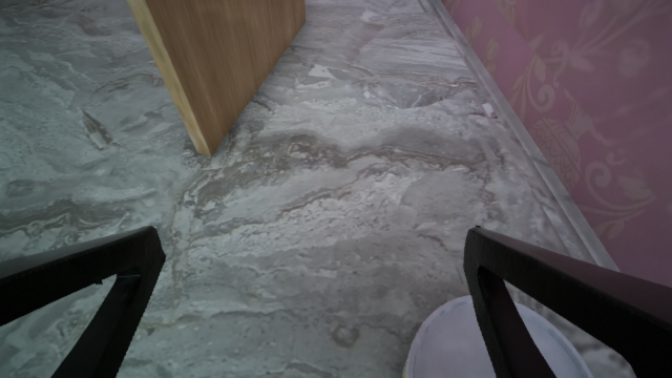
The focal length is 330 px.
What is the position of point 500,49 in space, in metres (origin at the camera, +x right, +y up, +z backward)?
(0.184, 0.155, -0.368)

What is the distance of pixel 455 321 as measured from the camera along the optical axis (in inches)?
5.67

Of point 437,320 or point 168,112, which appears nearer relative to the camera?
point 437,320

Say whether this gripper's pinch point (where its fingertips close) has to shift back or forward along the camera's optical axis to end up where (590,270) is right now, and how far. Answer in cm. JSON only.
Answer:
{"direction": "back", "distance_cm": 4.4}

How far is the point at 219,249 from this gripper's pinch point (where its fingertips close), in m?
0.121

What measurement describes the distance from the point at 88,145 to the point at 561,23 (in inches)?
15.67

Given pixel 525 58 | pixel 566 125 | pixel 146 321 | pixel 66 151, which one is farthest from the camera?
pixel 525 58

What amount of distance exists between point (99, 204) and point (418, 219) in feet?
0.699

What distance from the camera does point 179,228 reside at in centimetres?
21.1

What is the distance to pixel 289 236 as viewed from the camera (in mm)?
210

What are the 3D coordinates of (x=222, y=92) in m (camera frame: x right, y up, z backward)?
(-0.082, 0.069, -0.236)

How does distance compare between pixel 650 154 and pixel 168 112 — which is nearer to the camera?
pixel 650 154

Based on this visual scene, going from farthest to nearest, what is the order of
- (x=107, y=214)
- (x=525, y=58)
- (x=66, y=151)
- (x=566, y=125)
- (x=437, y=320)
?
(x=525, y=58) → (x=566, y=125) → (x=66, y=151) → (x=107, y=214) → (x=437, y=320)

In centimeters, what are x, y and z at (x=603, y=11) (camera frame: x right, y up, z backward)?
(20.0, 13.3, -24.6)

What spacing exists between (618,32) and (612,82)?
0.113 feet

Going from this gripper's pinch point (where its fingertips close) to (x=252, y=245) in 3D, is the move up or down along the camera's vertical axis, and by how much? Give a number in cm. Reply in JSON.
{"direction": "down", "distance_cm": 2.0}

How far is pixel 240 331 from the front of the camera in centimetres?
17.7

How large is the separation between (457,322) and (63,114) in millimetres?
321

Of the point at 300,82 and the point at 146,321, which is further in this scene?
the point at 300,82

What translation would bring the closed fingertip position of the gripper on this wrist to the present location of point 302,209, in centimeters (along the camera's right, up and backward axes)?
(-1.4, 0.2, -11.9)

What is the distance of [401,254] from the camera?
206mm

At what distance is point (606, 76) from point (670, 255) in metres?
0.134

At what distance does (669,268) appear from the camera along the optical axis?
219 mm

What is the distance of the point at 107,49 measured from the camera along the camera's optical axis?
318 mm

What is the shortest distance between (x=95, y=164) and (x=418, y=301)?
24.2 centimetres

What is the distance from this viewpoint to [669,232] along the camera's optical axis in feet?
0.711

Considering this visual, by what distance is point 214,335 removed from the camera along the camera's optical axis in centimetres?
17.5
